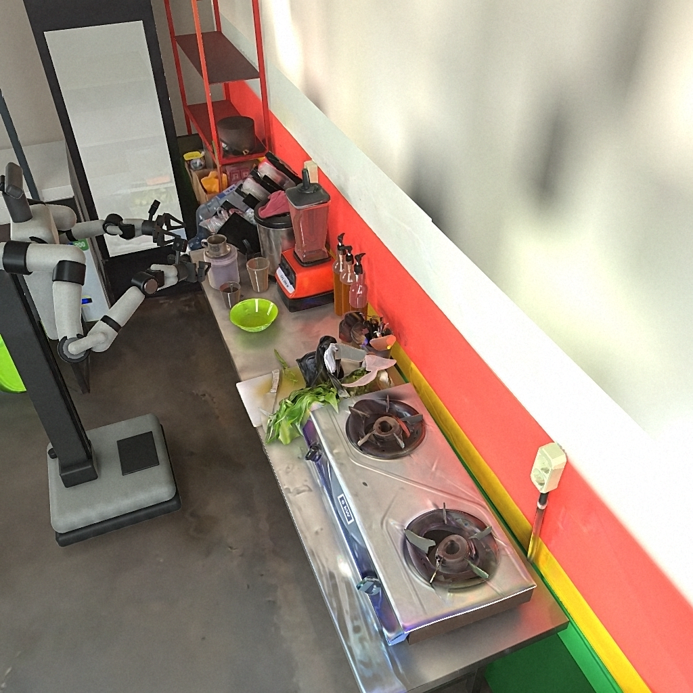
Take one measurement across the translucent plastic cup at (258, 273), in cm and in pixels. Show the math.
True size ≈ 13.6 cm
Edges: (258, 257), (258, 291)
Size in pixels = 291 − 257 = 34 px
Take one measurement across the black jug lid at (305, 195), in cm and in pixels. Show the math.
True size ≈ 13.4 cm
Edges: (289, 199), (326, 191)
Size in pixels = √((326 − 289)² + (199 − 191)²) = 38 px
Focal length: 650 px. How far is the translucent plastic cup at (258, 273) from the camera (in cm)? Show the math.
Distance = focal length × true size / size in pixels = 650 × 13.6 / 34 = 260.0 cm
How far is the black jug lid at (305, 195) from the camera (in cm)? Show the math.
Distance = focal length × true size / size in pixels = 650 × 13.4 / 38 = 229.2 cm
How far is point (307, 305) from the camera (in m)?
2.457
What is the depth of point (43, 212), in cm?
198.6
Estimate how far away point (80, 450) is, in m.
2.512
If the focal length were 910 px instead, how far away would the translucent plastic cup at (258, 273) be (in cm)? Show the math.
Distance = focal length × true size / size in pixels = 910 × 13.6 / 34 = 364.0 cm
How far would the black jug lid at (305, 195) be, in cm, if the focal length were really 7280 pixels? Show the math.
Distance = focal length × true size / size in pixels = 7280 × 13.4 / 38 = 2567.2 cm
